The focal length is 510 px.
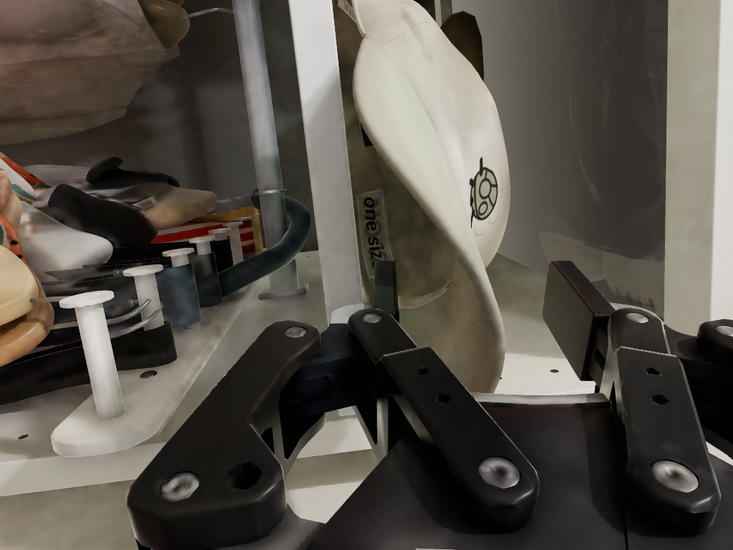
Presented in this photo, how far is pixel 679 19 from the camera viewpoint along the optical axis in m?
0.25

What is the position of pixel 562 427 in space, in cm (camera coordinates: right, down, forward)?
(3.6, 2.8, 9.4)

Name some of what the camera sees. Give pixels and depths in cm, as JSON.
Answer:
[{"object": "dark blue curved tube", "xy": [285, 248], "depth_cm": 47.0}]

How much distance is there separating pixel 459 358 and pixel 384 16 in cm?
14.7

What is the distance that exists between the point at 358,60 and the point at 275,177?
0.34 m

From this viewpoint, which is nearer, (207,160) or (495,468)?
(495,468)

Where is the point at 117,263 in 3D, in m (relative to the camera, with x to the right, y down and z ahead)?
(-0.204, -0.010, 0.418)

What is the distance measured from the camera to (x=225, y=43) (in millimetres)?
766

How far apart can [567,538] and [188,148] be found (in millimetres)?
817

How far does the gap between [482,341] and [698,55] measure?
187 millimetres

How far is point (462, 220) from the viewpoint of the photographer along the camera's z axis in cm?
16.3

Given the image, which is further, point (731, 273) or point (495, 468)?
point (731, 273)

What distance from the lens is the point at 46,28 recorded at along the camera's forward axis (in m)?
0.41

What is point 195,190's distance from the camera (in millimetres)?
548

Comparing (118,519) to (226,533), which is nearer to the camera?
(226,533)

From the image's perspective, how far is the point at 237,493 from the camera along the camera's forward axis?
78mm

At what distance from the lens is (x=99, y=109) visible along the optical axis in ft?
2.13

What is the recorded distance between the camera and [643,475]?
7.4 centimetres
